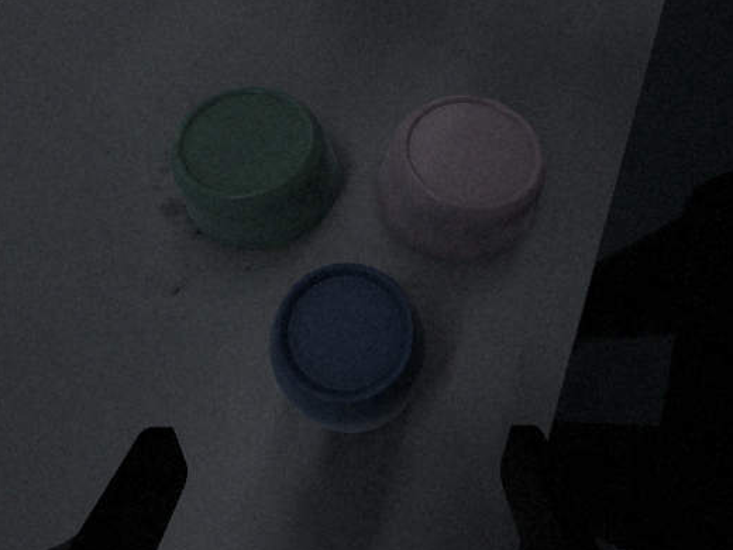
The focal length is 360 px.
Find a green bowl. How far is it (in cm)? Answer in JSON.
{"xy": [233, 192], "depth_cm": 21.3}
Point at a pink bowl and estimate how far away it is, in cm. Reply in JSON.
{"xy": [447, 189], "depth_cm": 21.6}
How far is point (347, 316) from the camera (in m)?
0.12
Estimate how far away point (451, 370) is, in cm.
22.0
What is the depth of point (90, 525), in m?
0.07
